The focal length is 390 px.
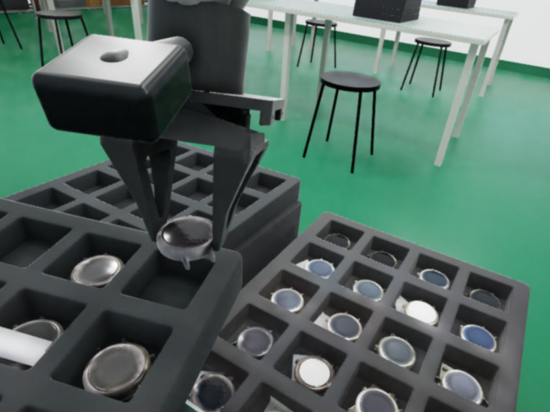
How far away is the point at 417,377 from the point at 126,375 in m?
0.27

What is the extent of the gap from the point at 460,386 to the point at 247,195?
14.22 inches

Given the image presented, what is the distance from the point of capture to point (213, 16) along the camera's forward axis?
0.657 ft

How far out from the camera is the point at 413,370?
0.41 m

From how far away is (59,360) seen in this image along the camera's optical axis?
248mm

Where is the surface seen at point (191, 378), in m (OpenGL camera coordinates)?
(-0.056, -0.116, -0.266)

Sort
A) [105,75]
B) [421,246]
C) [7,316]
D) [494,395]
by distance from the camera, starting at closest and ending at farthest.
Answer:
[105,75]
[7,316]
[494,395]
[421,246]

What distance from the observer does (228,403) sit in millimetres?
344

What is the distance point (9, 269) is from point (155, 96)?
0.843 ft

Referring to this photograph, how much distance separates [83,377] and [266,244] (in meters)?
0.35

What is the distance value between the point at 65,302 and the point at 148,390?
10.5cm

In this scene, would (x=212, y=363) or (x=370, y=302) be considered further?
(x=370, y=302)

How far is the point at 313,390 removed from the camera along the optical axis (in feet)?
1.21

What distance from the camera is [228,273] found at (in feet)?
1.05

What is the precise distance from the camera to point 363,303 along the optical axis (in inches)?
17.72

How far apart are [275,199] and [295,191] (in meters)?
0.06

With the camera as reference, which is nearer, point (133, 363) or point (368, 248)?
point (133, 363)

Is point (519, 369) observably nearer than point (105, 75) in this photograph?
No

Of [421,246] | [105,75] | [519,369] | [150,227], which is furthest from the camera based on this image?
[421,246]

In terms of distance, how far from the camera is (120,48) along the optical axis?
0.494 ft

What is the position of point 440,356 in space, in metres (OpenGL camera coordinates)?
(0.173, -0.156, -0.393)

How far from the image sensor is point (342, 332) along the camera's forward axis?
1.401 feet

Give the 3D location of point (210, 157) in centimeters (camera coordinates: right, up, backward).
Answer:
(-11.2, 8.5, -67.9)
